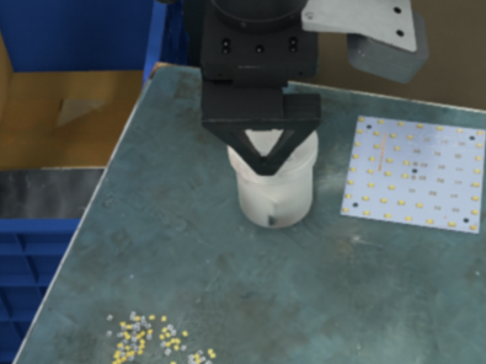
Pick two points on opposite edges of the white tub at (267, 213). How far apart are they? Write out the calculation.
Actual span ≈ 5.3 cm
Edges: (240, 201), (312, 196)
Apparent span = √((312 - 240)² + (201 - 196)²) = 72 px
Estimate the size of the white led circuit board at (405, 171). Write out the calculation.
Actual span ≈ 9.9 cm
Edges: (349, 164), (482, 182)
Apparent span = √((482 - 349)² + (182 - 164)²) = 134 px
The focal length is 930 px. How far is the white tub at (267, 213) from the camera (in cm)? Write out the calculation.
Distance from the camera = focal length × actual span / apparent span = 930 × 5.3 / 72 = 68.5 cm
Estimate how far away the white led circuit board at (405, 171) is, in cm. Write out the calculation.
Distance from the camera = focal length × actual span / apparent span = 930 × 9.9 / 134 = 68.7 cm
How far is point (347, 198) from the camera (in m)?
0.693
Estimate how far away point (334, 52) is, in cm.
122.2
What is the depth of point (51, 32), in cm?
136.1
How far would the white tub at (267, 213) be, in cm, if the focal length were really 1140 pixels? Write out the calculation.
Distance from the camera = focal length × actual span / apparent span = 1140 × 5.3 / 72 = 83.9 cm
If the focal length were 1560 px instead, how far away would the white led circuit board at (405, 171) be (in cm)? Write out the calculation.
Distance from the camera = focal length × actual span / apparent span = 1560 × 9.9 / 134 = 115.3 cm
